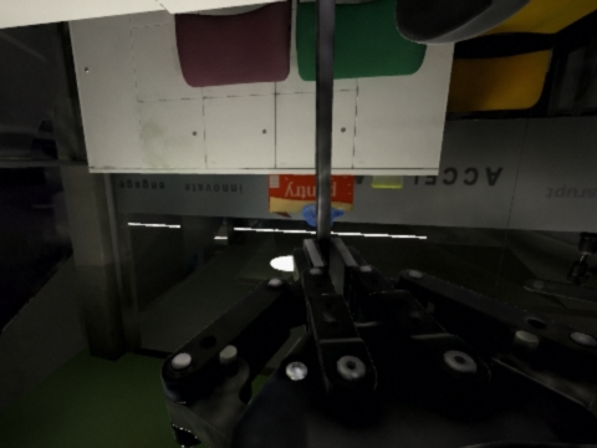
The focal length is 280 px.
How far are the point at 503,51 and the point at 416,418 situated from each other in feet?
6.49

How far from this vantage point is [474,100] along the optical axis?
1.56 meters

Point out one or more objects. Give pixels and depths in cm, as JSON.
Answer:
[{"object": "plum chair", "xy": [264, 34], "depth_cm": 111.6}, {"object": "silver ladle", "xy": [326, 39], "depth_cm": 12.8}]

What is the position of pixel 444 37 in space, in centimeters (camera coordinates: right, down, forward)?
(7.4, -9.7, 15.8)

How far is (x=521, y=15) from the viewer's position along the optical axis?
1235mm

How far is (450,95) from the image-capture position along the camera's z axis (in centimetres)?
155.0

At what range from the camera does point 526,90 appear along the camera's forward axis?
1505 mm

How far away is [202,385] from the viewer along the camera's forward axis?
0.08 m

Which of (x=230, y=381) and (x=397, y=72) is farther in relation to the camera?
(x=397, y=72)

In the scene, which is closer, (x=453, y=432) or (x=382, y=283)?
(x=453, y=432)

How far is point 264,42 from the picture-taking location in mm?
1125

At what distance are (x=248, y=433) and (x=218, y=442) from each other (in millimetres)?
15

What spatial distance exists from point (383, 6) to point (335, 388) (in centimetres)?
137.6

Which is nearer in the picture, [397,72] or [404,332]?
[404,332]

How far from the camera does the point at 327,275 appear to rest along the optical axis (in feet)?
0.40

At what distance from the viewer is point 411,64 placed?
113.4cm

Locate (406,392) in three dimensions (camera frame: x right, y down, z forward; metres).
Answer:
(0.025, 0.041, 0.072)

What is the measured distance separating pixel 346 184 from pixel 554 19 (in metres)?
1.05
